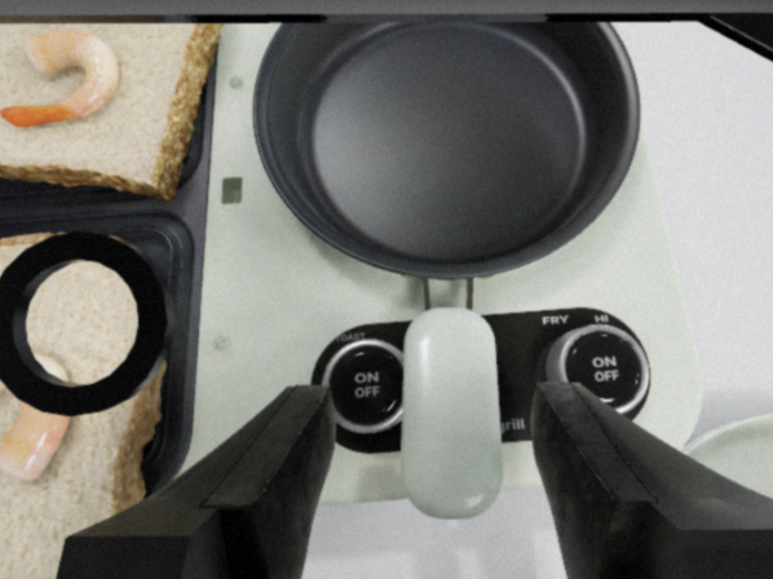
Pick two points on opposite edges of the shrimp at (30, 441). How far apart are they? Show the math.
Physical span: about 1.6 cm
Endpoints: (10, 429), (52, 454)
Apparent span = sqrt((52 - 10)^2 + (454 - 429)^2) = 49 px
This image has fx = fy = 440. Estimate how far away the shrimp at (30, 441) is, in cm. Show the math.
Depth = focal length * physical span / apparent span = 440 * 1.6 / 49 = 14.4 cm
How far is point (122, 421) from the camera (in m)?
0.157
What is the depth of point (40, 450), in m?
0.146
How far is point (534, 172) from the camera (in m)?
0.212
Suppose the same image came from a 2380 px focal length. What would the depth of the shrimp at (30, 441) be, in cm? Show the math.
Depth = focal length * physical span / apparent span = 2380 * 1.6 / 49 = 77.7 cm
